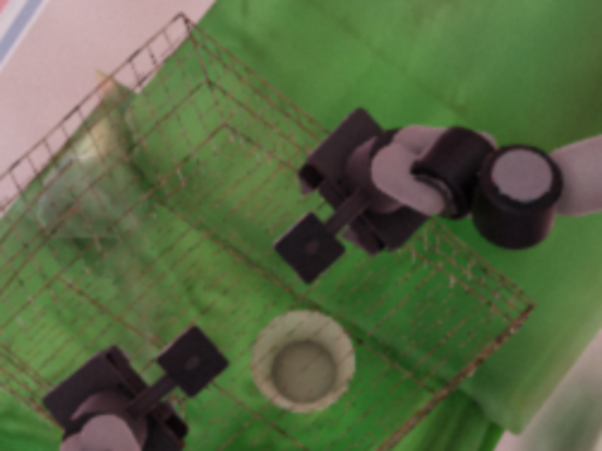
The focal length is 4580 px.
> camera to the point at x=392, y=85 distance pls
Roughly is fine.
Close to 4.0 metres.
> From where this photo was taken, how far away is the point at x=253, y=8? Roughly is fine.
I'd say 4.1 metres.
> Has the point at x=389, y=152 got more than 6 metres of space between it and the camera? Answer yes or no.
no
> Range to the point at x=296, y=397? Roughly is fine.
Maybe 3.9 metres.
